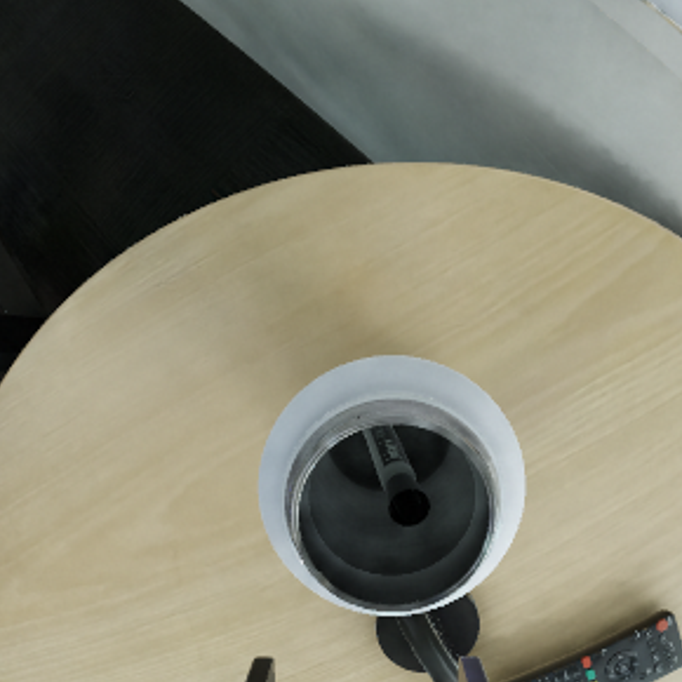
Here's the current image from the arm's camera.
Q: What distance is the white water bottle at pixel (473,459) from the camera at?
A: I'd estimate 16.4 centimetres.
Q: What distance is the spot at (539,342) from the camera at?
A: I'd estimate 38.9 centimetres.
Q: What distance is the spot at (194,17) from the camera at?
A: I'd estimate 110.4 centimetres.
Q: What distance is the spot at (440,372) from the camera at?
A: I'd estimate 19.4 centimetres.
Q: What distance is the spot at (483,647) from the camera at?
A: I'd estimate 38.5 centimetres.
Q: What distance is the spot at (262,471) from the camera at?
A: I'd estimate 19.8 centimetres.
